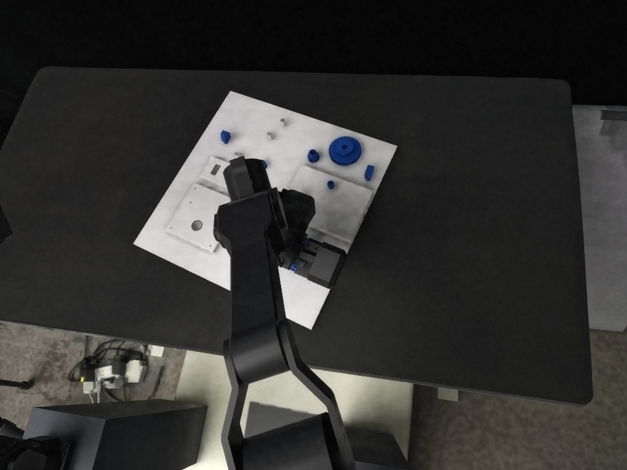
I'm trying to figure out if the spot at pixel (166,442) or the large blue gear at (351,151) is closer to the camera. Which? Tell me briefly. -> The large blue gear at (351,151) is nearer the lens.
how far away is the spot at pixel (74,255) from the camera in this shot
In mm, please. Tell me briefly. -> The camera is 785 mm from the spot at pixel (74,255).
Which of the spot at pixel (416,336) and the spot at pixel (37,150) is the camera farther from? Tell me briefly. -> the spot at pixel (37,150)
